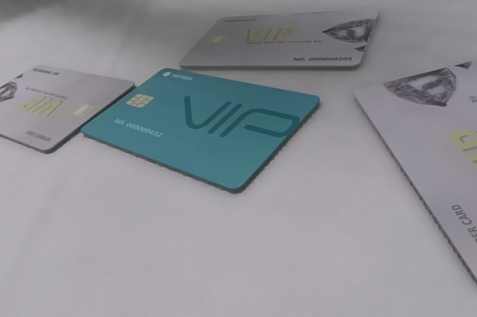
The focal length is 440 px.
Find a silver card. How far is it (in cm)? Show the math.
Location: (232, 36)
Endpoints: (201, 38), (369, 38)
Span in the image = 369 − 201 = 168 px
Real span ≈ 8.5 cm
Depth = focal length × real span / span in the image = 440 × 8.5 / 168 = 22.3 cm
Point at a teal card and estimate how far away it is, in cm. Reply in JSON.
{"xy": [174, 119], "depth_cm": 17.7}
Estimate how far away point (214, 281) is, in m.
0.114
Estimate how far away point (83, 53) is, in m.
0.264
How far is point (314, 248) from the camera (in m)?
0.115
